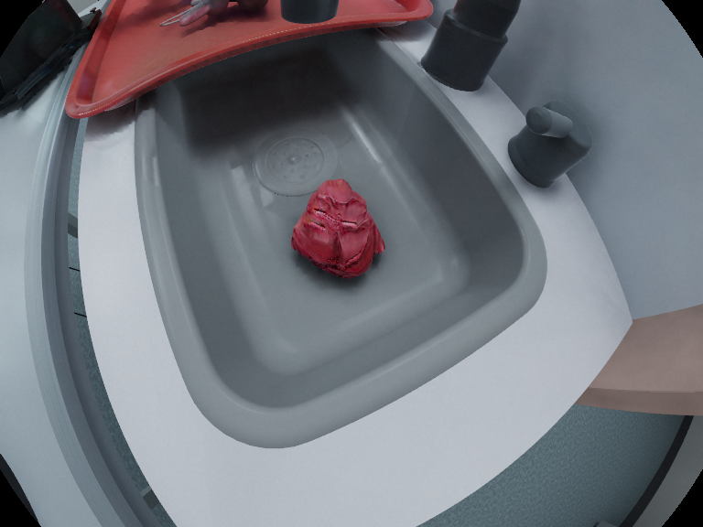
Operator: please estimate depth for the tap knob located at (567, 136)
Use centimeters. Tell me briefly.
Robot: It's about 9.8 centimeters away.
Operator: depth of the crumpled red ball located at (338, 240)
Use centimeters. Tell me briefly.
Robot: Looks like 14.2 centimeters.
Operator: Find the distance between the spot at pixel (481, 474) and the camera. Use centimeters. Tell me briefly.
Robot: 9.1 centimeters from the camera.
